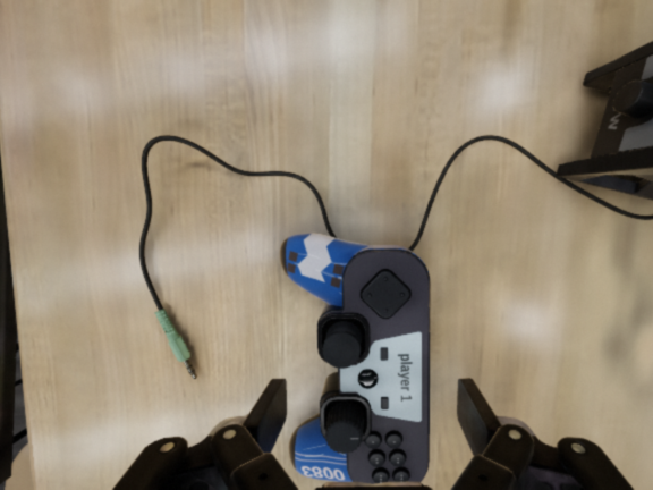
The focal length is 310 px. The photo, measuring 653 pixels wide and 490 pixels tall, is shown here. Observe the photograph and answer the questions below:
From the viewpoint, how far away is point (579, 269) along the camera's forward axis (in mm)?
181

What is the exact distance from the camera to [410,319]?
15.9cm

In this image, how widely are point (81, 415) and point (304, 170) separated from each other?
22.8 cm

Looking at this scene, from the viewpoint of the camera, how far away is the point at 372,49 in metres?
0.186

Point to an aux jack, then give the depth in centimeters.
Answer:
(178, 340), 21.7 centimeters

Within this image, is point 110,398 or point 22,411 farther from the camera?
point 22,411

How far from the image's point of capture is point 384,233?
0.197 m

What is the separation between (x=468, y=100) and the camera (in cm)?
18.0

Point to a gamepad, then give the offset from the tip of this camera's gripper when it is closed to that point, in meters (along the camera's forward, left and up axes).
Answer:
(372, 358), offset (-0.002, 0.000, 0.012)

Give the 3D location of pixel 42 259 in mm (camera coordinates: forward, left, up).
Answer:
(231, 180, -9)

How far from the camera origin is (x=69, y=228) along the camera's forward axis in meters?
0.226

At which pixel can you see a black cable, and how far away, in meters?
(287, 174), 0.198 meters

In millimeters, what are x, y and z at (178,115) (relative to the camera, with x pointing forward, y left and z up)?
(207, 89, 81)

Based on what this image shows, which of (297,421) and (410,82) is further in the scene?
(297,421)

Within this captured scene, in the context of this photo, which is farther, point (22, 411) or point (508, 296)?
point (22, 411)

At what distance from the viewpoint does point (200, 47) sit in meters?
0.201

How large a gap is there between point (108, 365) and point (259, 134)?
18.6 cm

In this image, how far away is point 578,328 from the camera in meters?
0.185

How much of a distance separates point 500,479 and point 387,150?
167 millimetres

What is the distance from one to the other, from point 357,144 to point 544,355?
7.38 inches
